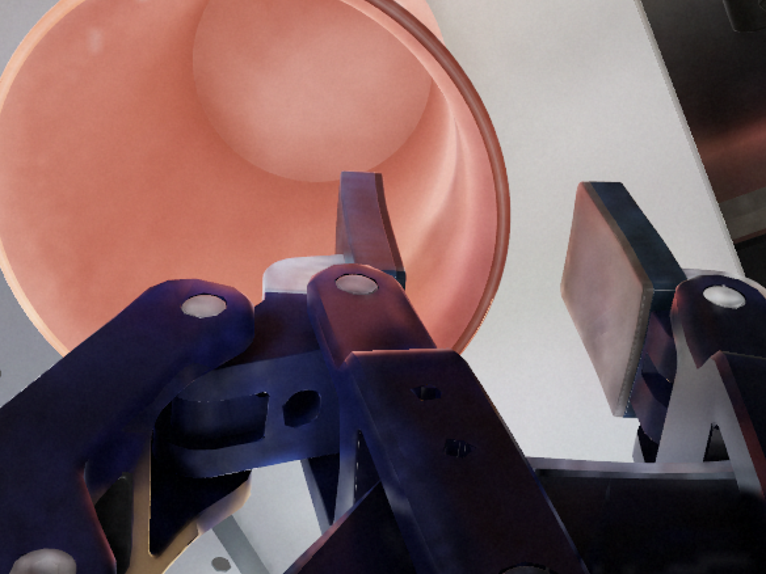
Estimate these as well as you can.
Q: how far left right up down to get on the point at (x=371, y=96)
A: Left: 1.2 cm, then up: 0.3 cm
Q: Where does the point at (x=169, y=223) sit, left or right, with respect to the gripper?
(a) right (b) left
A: b
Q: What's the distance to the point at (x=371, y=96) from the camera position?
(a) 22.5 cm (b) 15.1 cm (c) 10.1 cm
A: a
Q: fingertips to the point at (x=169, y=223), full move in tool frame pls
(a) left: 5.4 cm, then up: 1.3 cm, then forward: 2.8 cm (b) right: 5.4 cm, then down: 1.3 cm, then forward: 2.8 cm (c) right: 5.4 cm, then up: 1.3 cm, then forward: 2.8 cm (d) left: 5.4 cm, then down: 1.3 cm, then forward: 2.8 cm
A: d
